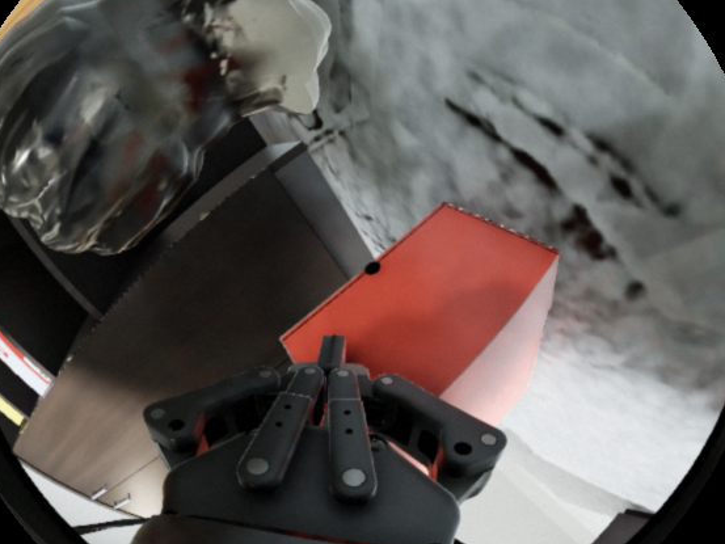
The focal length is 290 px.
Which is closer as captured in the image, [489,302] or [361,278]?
[489,302]

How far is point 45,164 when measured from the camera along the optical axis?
3.20 inches

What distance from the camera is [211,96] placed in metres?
0.171

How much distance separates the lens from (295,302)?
0.511 meters

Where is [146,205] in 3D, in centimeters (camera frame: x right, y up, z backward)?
(-15.5, 4.7, -16.4)

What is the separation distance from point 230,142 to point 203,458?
2.422ft

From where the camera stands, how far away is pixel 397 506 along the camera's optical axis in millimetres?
57

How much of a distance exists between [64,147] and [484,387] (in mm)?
303

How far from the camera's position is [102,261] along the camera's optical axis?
43.5 centimetres

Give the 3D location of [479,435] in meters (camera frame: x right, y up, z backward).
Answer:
(0.038, -0.053, -0.078)

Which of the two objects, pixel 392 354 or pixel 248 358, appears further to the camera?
pixel 248 358

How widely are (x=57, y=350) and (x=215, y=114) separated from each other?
2.135ft

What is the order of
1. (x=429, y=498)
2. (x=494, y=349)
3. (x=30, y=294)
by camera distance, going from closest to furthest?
1. (x=429, y=498)
2. (x=494, y=349)
3. (x=30, y=294)

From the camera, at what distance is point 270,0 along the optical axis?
0.391 ft

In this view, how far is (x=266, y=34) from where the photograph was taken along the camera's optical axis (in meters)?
0.142

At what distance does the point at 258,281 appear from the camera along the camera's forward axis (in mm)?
462

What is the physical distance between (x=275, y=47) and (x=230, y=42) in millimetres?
33
